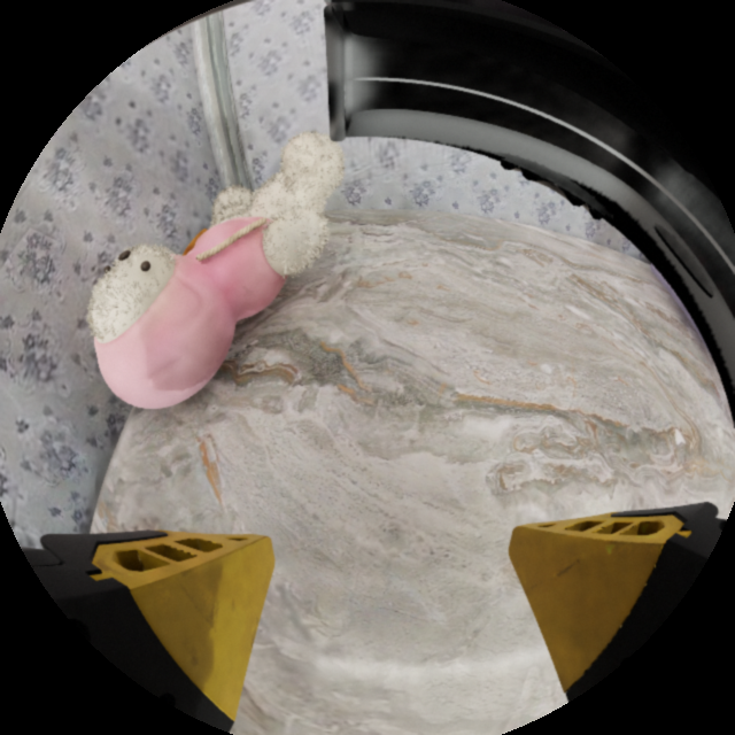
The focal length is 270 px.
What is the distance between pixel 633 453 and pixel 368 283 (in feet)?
0.958

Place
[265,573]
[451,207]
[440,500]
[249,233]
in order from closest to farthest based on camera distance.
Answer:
[265,573] → [440,500] → [249,233] → [451,207]

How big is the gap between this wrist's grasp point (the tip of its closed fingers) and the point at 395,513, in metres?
0.062

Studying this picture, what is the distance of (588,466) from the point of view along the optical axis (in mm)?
134

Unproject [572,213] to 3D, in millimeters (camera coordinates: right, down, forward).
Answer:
(378, -285, 337)

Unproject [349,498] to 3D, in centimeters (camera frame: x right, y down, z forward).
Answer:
(-1.0, 7.4, 14.0)

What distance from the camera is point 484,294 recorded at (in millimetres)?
247

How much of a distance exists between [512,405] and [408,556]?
121 millimetres

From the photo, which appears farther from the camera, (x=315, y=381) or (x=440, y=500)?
(x=315, y=381)

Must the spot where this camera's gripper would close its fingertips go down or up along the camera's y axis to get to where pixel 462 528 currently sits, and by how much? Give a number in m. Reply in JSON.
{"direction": "down", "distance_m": 0.027}

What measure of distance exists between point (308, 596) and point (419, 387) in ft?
0.493

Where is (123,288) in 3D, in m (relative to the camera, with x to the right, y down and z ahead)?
(-0.135, -0.043, 0.101)

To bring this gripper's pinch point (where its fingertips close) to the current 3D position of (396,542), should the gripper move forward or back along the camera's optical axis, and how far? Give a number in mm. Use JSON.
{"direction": "forward", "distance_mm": 49}

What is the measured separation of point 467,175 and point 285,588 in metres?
0.532

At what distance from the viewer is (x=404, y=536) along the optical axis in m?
0.125

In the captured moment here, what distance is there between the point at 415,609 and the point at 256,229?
0.262m

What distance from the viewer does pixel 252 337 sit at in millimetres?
225

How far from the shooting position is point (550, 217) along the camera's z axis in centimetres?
35.9

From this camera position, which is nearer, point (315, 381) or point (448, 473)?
point (448, 473)

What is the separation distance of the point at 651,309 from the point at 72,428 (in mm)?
738

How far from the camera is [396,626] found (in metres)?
0.092

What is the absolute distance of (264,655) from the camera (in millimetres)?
78

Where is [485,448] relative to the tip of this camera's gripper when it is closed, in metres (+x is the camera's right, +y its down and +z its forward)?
(0.064, -0.012, 0.078)

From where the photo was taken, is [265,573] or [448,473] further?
[448,473]

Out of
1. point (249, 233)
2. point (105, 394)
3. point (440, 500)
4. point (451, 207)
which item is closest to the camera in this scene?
point (440, 500)

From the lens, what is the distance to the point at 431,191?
37.3 cm

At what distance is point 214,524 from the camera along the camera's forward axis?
0.128 meters
